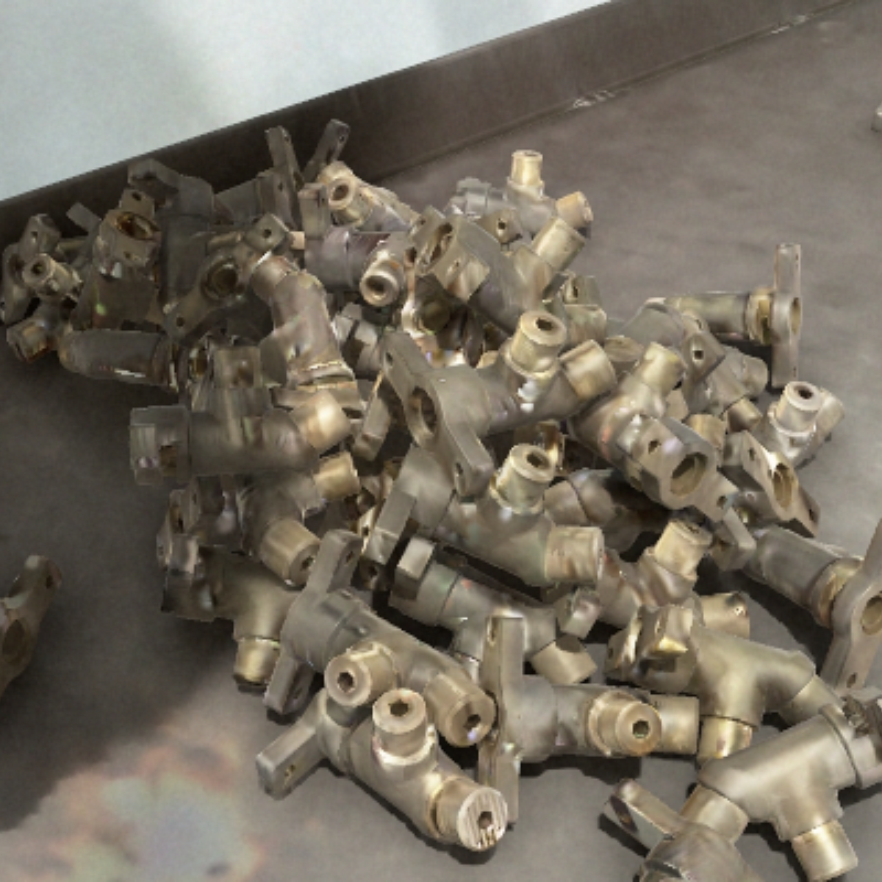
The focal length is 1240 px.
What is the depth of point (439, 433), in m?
0.224
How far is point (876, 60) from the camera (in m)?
0.483
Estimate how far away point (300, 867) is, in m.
0.216
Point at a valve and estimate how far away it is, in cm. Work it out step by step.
Position in the image: (256, 435)
Edge pixels: (130, 422), (337, 403)
Size in pixels = sqrt((337 - 130)^2 + (422 - 403)^2) = 208 px
Actual size ≈ 3.9 cm
Depth = focal length * actual size / size in pixels = 1240 * 3.9 / 208 = 23.2 cm
